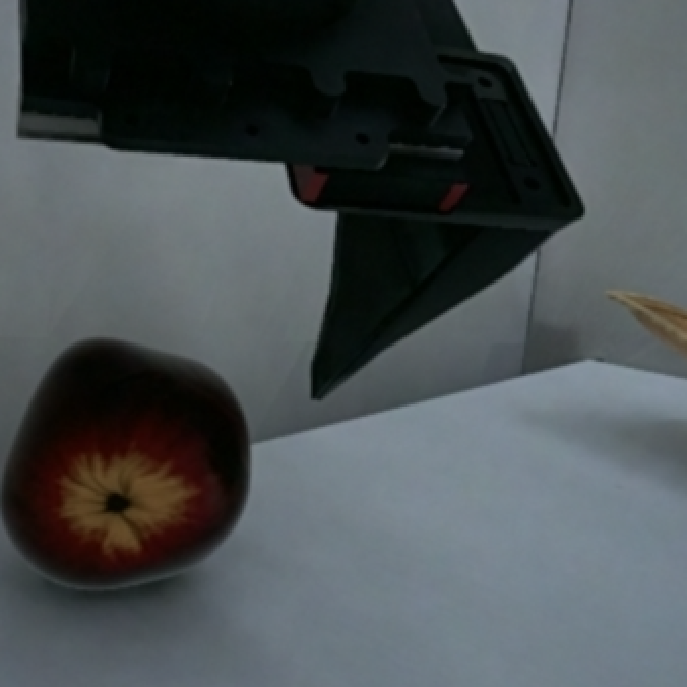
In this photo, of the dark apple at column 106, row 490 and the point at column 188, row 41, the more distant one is the dark apple at column 106, row 490.
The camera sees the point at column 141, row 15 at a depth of 12.5 centimetres.
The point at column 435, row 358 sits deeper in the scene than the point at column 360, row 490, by 28.9 centimetres.
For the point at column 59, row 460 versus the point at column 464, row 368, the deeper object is the point at column 464, row 368.
